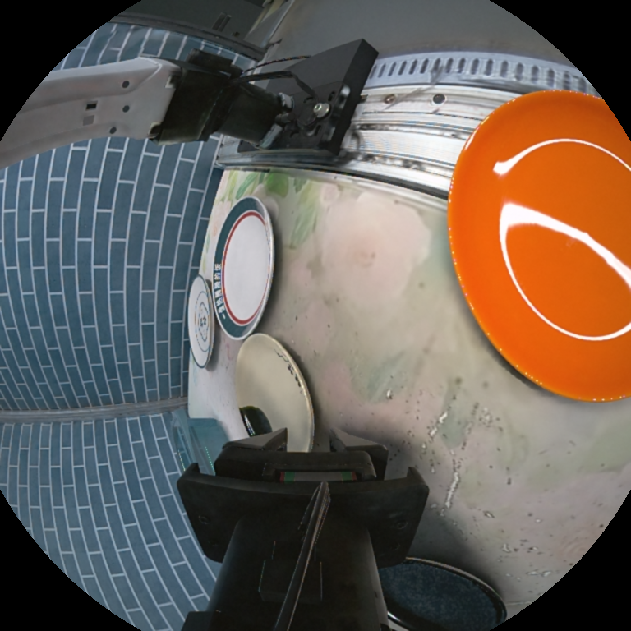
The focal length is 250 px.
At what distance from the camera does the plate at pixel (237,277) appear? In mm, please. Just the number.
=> 321
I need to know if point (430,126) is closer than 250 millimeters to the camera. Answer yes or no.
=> Yes.
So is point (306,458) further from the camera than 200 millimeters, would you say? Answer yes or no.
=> No.
